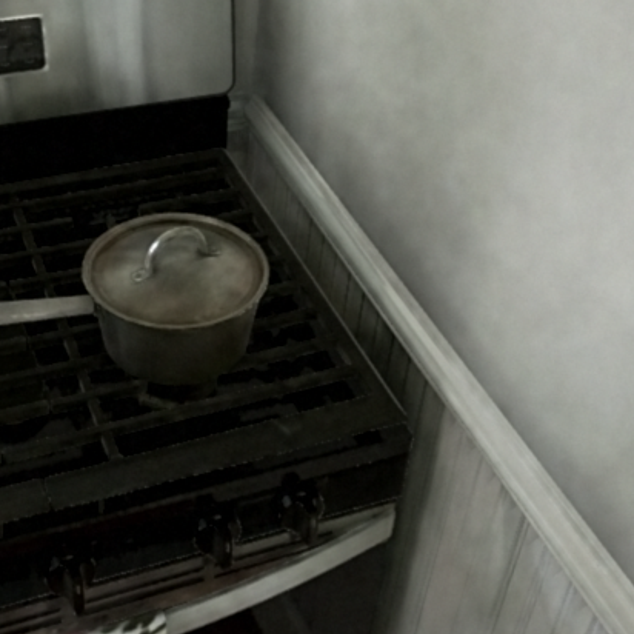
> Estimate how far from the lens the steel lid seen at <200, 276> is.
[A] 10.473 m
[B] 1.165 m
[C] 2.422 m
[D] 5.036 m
B
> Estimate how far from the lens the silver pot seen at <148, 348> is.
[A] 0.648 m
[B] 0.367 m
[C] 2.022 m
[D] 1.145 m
D
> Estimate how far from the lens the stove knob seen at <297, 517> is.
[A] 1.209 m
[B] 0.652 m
A
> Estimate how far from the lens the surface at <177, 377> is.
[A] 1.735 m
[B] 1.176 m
B
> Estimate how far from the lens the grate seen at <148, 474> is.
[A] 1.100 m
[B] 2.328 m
A
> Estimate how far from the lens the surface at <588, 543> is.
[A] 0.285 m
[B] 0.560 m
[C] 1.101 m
C
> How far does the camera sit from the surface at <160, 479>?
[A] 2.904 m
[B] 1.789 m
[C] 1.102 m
C
